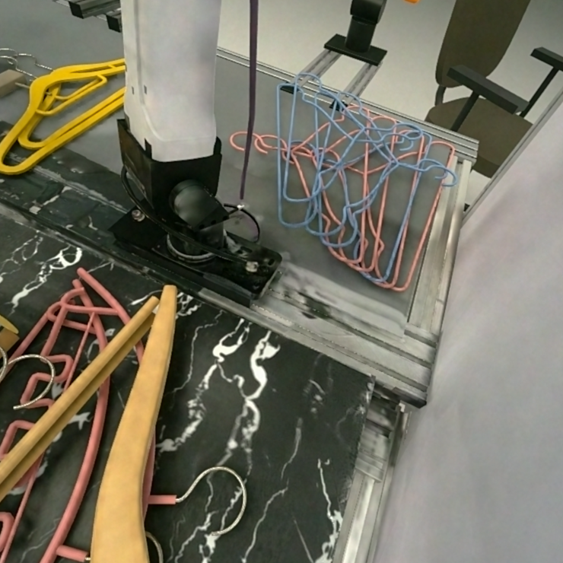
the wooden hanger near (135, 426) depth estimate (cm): 26.2
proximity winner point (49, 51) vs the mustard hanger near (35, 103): mustard hanger near (35, 103)
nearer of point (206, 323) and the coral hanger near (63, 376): coral hanger near (63, 376)
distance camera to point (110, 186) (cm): 47.0
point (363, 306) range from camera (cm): 41.0
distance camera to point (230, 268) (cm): 38.7
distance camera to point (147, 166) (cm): 26.2
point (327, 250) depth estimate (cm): 45.7
